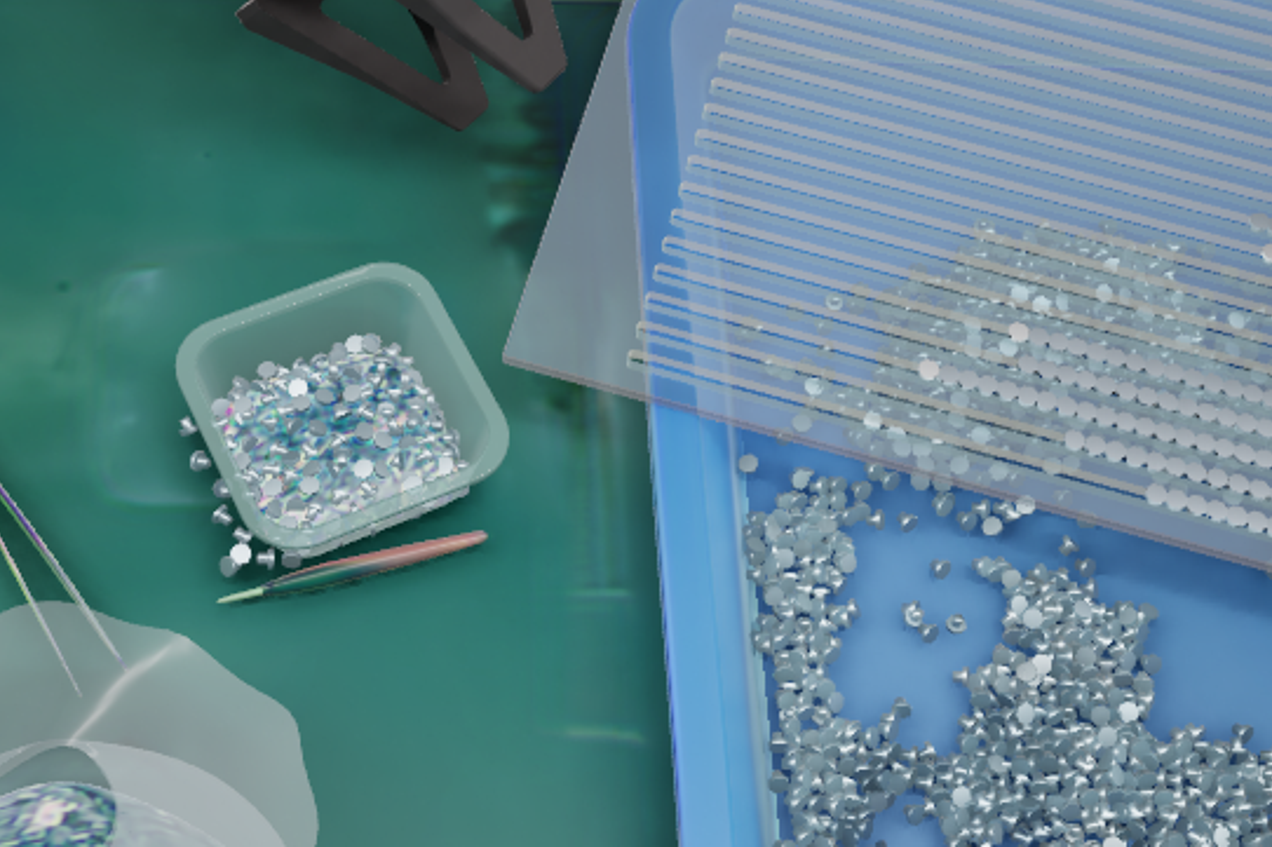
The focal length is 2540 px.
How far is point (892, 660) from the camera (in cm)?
73.9
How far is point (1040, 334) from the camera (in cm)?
76.3
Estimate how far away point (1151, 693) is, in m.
0.73
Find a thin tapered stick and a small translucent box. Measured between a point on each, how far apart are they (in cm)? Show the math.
Thin tapered stick: at (371, 561), depth ≈ 73.9 cm
Small translucent box: at (393, 308), depth ≈ 77.4 cm
Offset in the image plane ≈ 7.4 cm
Depth offset = 77.4 - 73.9 = 3.5 cm
Distance = sqrt(offset in the image plane^2 + depth offset^2) = sqrt(7.4^2 + 3.5^2) = 8.2 cm
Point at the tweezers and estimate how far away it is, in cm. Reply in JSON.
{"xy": [52, 561], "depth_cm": 73.0}
